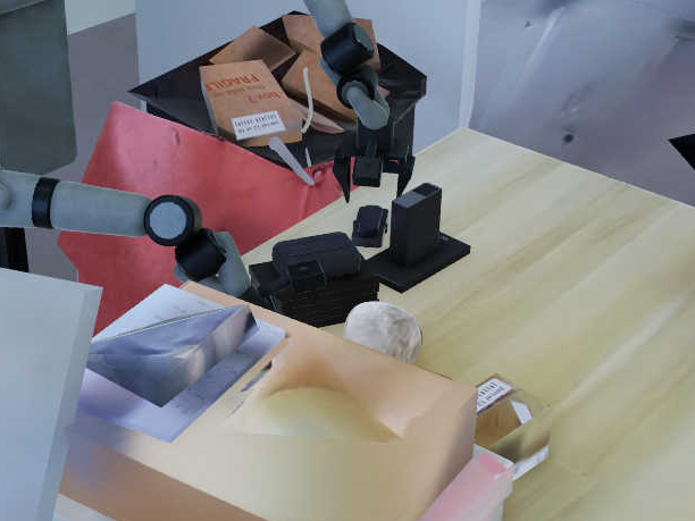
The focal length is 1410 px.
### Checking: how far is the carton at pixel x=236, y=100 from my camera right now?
about 2.80 m

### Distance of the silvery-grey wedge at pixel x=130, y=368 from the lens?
about 1.29 m

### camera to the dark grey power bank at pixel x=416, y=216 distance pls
about 2.09 m

